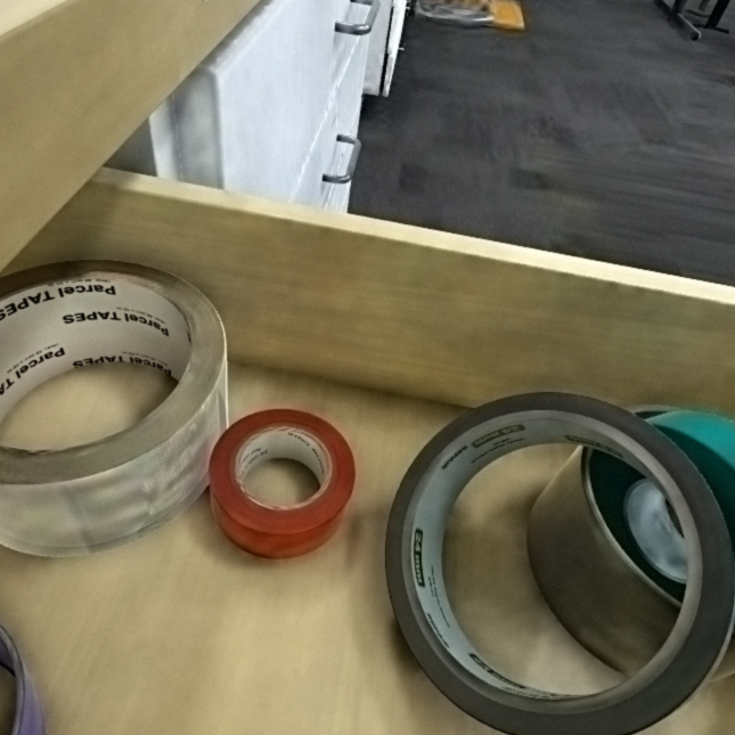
The clear tape roll seen at x=80, y=507 lies at roughly 6.3 inches from the camera.
From the lens, the point at x=274, y=620 is about 7.0 inches away.
The camera's distance to the small red tape seen at x=303, y=528 comes out to 7.1 inches.
The camera depth at the point at x=660, y=482 is 5.8 inches.
The dark grey tape seen at x=465, y=435 lies at roughly 7.2 inches from the camera.
The small red tape seen at x=303, y=528 and the clear tape roll seen at x=80, y=507 are 2.7 inches apart.
